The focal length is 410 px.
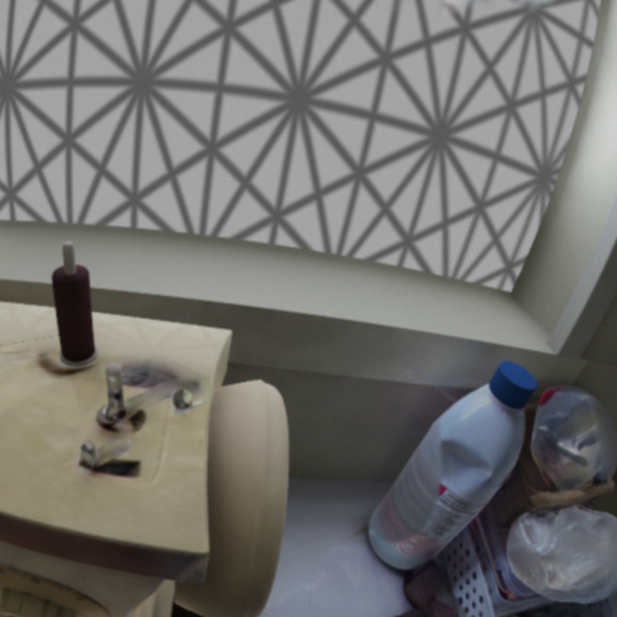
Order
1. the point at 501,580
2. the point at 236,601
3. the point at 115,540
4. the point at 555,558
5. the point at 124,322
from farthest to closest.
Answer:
1. the point at 501,580
2. the point at 555,558
3. the point at 124,322
4. the point at 236,601
5. the point at 115,540

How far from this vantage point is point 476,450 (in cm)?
28.2

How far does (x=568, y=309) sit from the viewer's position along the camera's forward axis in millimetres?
377

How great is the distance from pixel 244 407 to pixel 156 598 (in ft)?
0.657

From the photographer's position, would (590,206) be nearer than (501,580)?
No

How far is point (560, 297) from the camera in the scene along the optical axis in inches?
16.33

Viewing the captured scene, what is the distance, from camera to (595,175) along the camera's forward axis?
366 millimetres

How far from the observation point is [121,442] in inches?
4.34

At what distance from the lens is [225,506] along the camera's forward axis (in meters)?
0.118

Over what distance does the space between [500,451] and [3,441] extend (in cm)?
30.8

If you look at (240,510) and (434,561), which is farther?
(434,561)

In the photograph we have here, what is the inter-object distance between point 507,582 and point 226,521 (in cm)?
32.5

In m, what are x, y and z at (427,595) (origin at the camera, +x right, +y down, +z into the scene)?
(0.131, 0.279, 0.330)

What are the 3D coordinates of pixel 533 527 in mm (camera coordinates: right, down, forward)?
(192, 169, 269)

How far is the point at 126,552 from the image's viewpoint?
0.303 ft

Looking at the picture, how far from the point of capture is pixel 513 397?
273 mm

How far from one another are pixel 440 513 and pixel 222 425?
0.842ft
